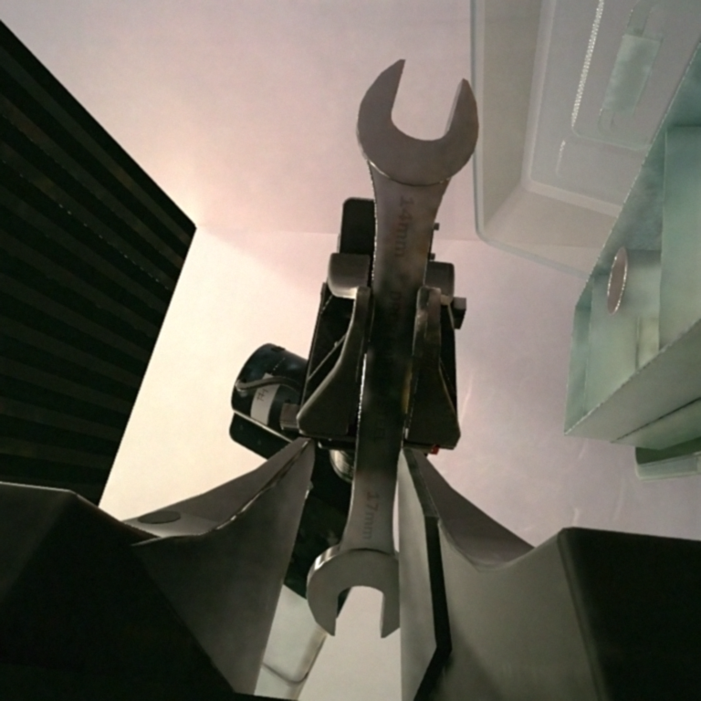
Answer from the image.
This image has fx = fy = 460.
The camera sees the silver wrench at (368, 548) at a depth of 16 cm.
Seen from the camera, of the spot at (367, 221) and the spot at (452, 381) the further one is the spot at (367, 221).
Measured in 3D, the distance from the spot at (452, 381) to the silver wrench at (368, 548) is 8 cm.
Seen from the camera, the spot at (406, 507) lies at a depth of 12 cm.
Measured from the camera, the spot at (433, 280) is 22 cm away.
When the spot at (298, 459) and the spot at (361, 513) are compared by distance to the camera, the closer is the spot at (298, 459).
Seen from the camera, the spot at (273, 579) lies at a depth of 11 cm.
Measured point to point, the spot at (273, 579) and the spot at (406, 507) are 4 cm apart.
